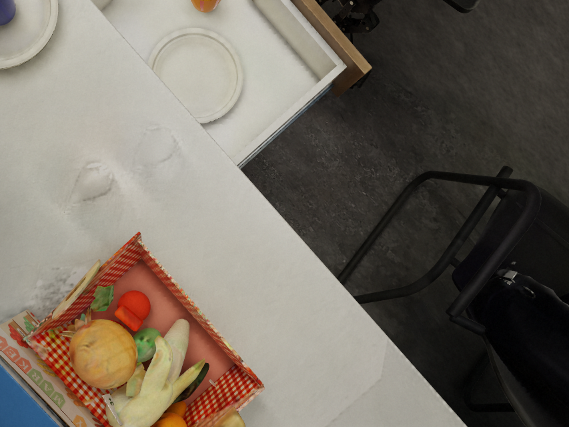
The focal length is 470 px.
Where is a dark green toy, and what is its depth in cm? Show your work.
Pixel: (191, 390)
Edge pixels: (179, 401), (209, 365)
Size in pixels = √((209 - 179)² + (401 - 365)²) = 47 px
Physical size ≈ 6.4 cm
Distance = focal length × physical size / size in pixels = 470 × 6.4 / 47 = 64.0 cm
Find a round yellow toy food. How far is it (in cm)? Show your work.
Pixel: (106, 343)
Edge pixels: (87, 311), (115, 387)
Size in pixels = √((115 - 87)² + (387 - 311)²) = 81 px
Physical size ≈ 10.3 cm
Distance = focal length × physical size / size in pixels = 470 × 10.3 / 81 = 59.8 cm
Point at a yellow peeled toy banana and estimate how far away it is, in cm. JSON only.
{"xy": [136, 403], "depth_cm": 59.4}
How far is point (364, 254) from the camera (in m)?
1.626
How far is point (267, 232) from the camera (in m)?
0.726
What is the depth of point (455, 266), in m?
1.187
